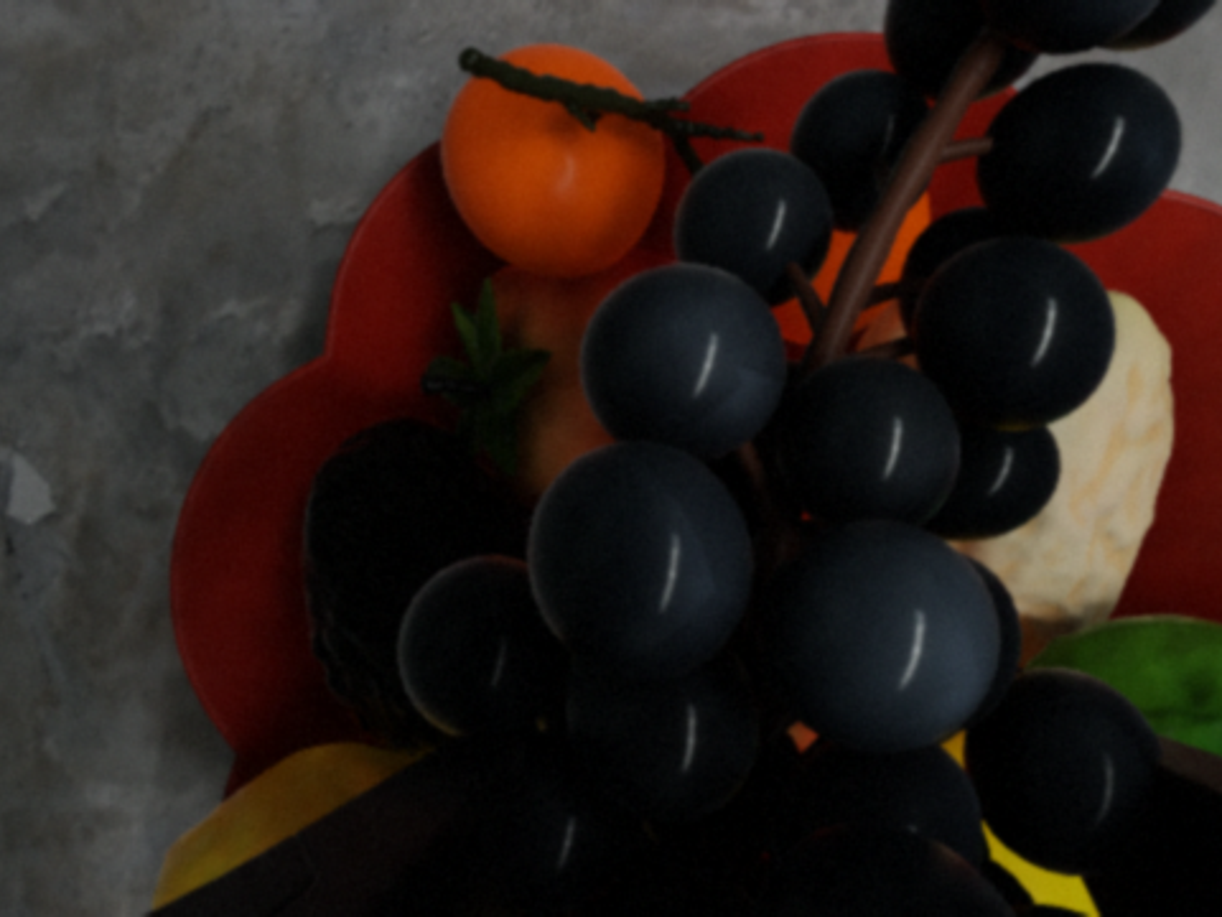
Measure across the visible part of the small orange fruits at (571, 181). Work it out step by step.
Physical size ≈ 4.1 cm
Edge pixels: (530, 272), (622, 74)
Apparent size = √((622 − 530)² + (272 − 74)²) = 218 px
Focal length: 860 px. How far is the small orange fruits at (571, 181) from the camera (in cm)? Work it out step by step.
Depth = focal length × physical size / apparent size = 860 × 4.1 / 218 = 16.2 cm
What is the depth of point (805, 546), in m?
0.064
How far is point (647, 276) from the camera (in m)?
0.071
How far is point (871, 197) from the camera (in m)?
0.098
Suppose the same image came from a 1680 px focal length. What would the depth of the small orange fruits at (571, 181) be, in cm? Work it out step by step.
Depth = focal length × physical size / apparent size = 1680 × 4.1 / 218 = 31.6 cm
